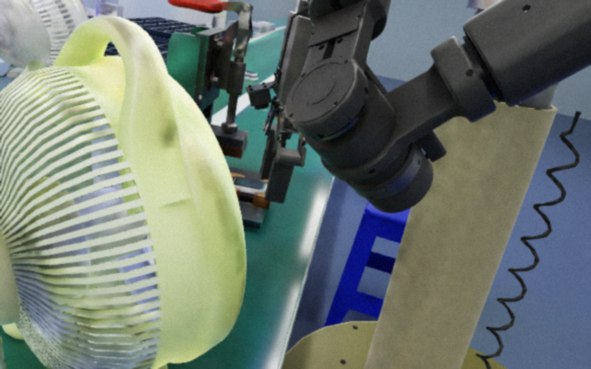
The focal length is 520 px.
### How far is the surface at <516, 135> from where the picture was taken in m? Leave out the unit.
0.70

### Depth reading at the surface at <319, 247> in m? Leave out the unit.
2.28

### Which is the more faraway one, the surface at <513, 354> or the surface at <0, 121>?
surface at <513, 354>

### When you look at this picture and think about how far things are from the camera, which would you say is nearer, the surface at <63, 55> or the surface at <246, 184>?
surface at <63, 55>

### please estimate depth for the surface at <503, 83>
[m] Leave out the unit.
0.36

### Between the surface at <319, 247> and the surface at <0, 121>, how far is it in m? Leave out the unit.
2.04

